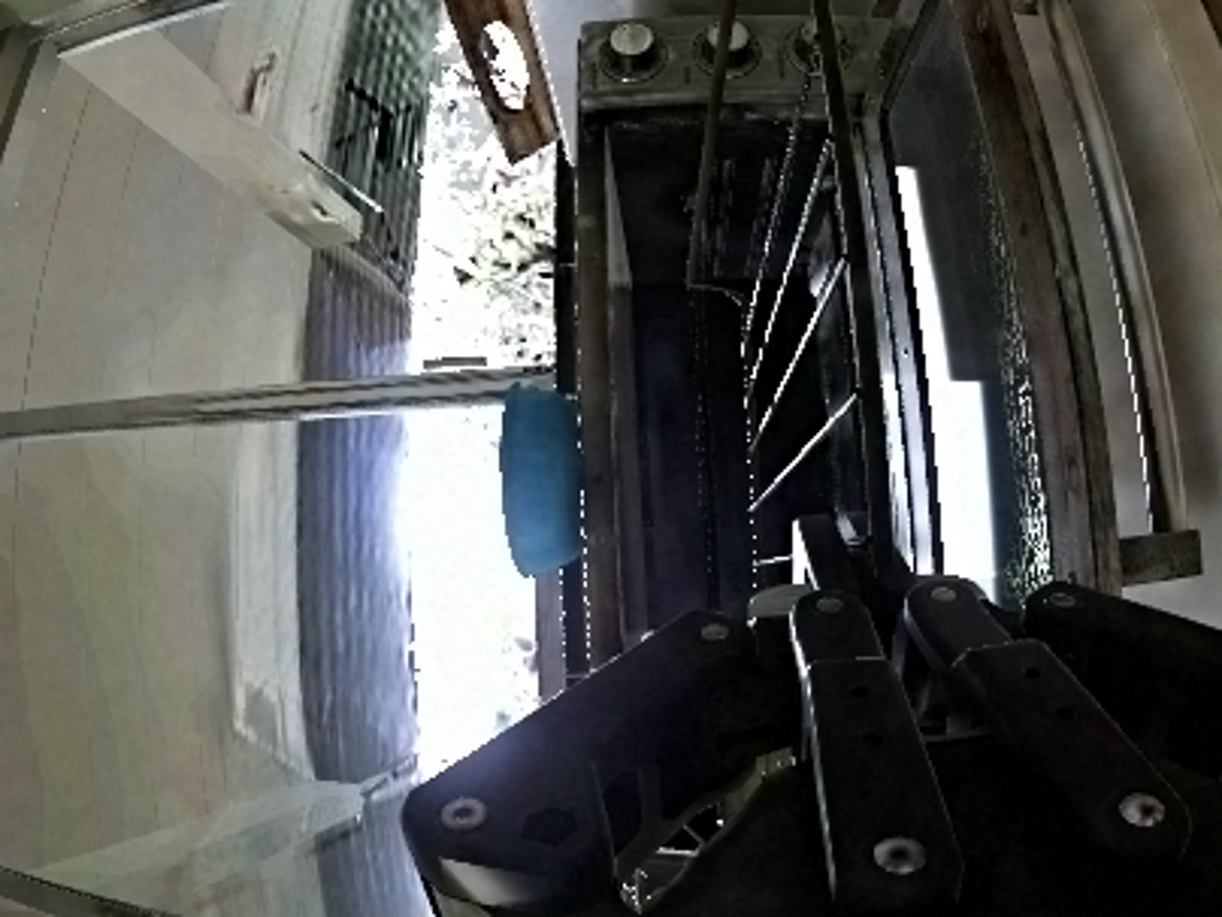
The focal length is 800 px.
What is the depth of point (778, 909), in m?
0.066
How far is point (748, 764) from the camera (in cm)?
11.7
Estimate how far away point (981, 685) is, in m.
0.091
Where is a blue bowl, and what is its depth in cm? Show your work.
Location: (558, 540)
Edge pixels: (541, 390), (541, 571)
Size in pixels = 571 - 390 = 181 px
Physical size ~ 10.2 cm
Depth = focal length * physical size / size in pixels = 800 * 10.2 / 181 = 45.1 cm
